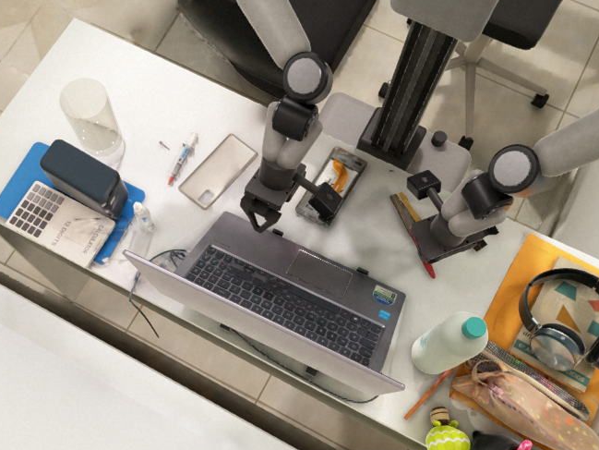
Would you mind estimating how wide the desk calculator is?
[A] 8 in [B] 4 in
-> [B] 4 in
Would you mind estimating how wide the phone back cover is?
[A] 2 in [B] 3 in [C] 5 in
-> [B] 3 in
So how far away from us is the pouch in this picture?
[A] 11 in [B] 23 in [C] 34 in [D] 16 in
-> [C] 34 in
Compute the real length of the phone back cover.
[A] 41 in [B] 11 in [C] 22 in [D] 6 in
-> [D] 6 in
Which is closer: the phone back cover, the headphones?
[A] the headphones [B] the phone back cover
-> [A] the headphones
What's the depth to the desk calculator?
[A] 167 in [B] 41 in [C] 82 in [D] 338 in
-> [B] 41 in
